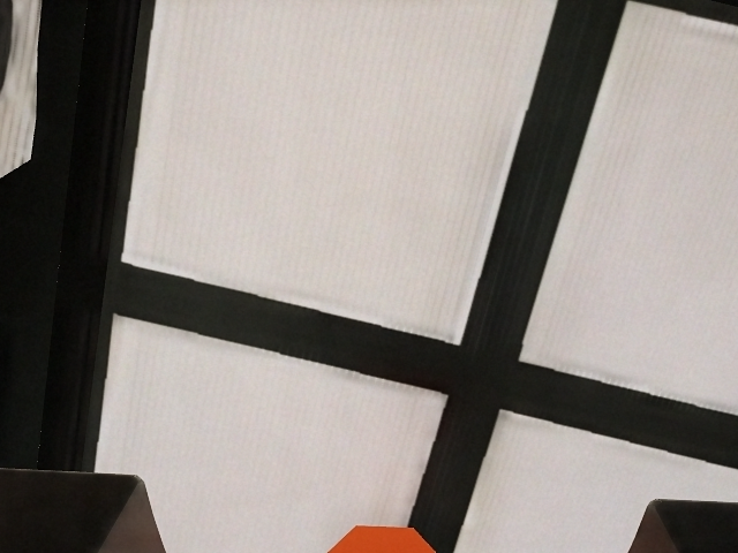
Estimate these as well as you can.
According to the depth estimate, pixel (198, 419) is 7.1 inches from the camera.
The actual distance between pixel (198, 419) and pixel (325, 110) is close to 3.4 inches.
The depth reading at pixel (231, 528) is 7.4 inches.
